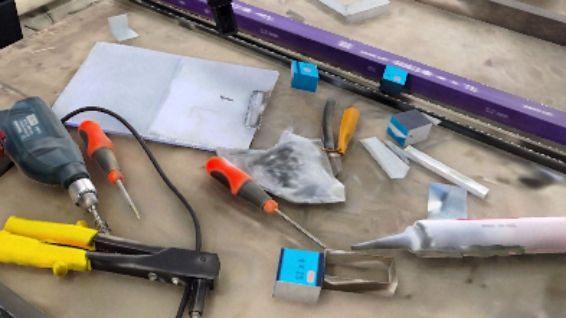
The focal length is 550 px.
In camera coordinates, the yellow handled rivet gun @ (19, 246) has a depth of 600mm.
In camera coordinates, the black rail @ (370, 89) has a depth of 936mm.
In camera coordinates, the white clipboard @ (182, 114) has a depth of 826mm.
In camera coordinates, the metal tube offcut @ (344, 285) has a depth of 626mm.
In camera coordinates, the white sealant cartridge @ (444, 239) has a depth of 661mm.
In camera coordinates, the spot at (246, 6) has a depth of 1066mm.
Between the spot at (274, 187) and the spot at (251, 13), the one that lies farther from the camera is the spot at (251, 13).
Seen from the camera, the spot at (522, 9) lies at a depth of 1179mm.
